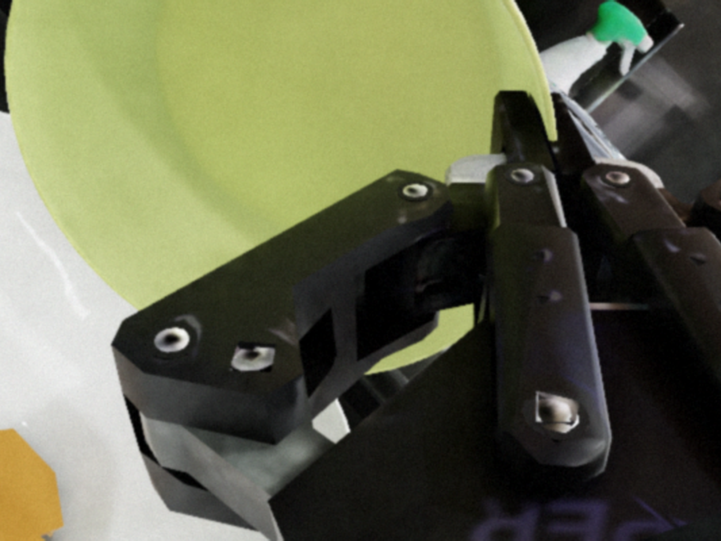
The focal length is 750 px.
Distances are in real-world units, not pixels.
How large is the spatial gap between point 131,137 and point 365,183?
6.3 centimetres

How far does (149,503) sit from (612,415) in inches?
7.05

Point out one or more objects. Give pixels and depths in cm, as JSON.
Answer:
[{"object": "spray bottle", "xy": [568, 64], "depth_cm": 94.6}]

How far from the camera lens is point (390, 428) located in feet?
0.279

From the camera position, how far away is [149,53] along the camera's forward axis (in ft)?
0.651

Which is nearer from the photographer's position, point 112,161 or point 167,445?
point 167,445

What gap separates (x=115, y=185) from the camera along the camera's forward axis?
0.197m

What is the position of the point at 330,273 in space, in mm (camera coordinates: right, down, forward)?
(-4, 0, 105)

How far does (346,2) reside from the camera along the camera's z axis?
7.12 inches

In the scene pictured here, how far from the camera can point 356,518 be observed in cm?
7.6

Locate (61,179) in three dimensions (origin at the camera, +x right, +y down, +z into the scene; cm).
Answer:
(-7.2, -2.2, 18.3)

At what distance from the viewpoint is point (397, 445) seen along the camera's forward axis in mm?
83

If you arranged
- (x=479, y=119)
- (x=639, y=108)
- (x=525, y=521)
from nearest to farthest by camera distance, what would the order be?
(x=525, y=521) < (x=479, y=119) < (x=639, y=108)

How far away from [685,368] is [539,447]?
2.7cm

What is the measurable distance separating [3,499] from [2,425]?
0.047 m

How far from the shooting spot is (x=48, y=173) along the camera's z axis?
0.588ft

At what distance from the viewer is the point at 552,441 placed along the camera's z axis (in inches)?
2.89

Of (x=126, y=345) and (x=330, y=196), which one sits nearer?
(x=126, y=345)
